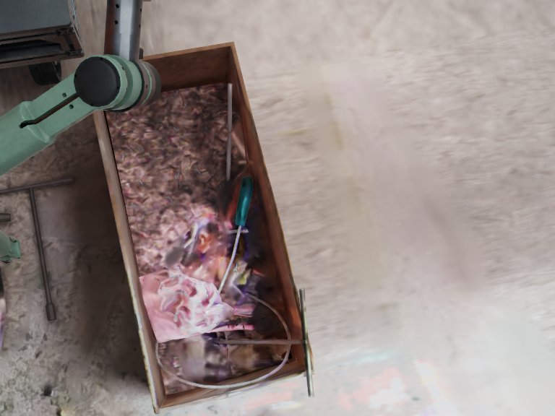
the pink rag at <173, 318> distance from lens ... 1185mm
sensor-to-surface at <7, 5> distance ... 1014mm
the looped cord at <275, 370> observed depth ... 1146mm
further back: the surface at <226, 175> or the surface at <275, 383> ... The surface at <226, 175>
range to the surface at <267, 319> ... 1263mm
